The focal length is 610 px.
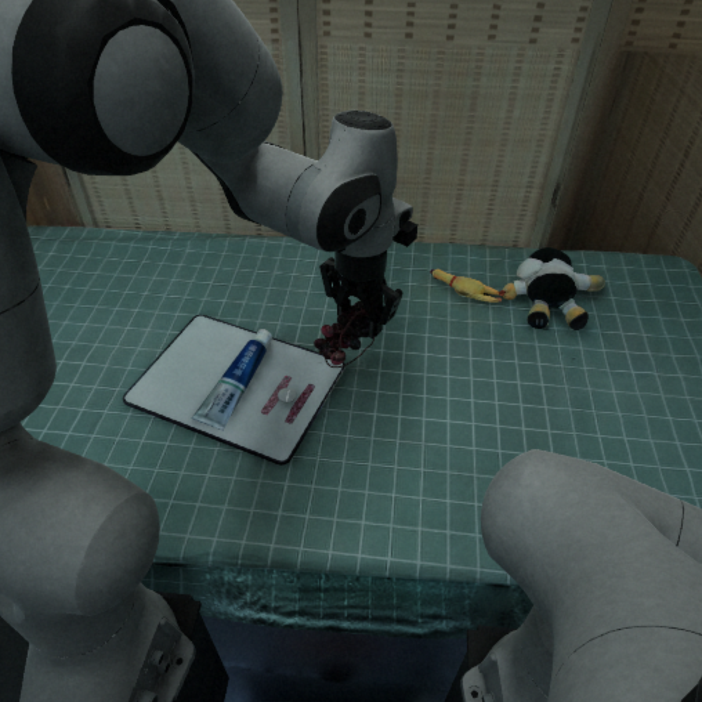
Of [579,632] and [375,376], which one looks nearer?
[579,632]

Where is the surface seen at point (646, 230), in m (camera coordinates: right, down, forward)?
(0.601, -0.246, 1.243)

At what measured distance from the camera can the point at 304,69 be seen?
1054 millimetres

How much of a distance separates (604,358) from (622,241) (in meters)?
0.342

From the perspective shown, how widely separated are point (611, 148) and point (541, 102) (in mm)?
167

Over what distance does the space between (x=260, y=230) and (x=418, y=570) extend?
0.797 metres

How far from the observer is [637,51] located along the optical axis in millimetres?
1005

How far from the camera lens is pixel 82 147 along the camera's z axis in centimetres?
32.2

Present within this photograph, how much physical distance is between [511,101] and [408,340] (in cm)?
46.0

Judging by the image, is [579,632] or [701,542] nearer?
[579,632]

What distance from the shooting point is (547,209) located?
122.4 cm

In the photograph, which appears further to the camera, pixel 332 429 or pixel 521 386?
pixel 521 386

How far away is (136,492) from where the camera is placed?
0.457 metres

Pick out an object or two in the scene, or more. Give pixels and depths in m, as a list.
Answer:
- yellow rubber chicken [460, 283]: 1.151 m
- small whiteboard [212, 353]: 1.048 m

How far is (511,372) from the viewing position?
3.391ft

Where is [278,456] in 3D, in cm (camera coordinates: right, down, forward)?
(-10.8, 15.7, 90.4)

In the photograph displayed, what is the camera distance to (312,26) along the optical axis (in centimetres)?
100.3

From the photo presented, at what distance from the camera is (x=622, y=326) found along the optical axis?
1113mm
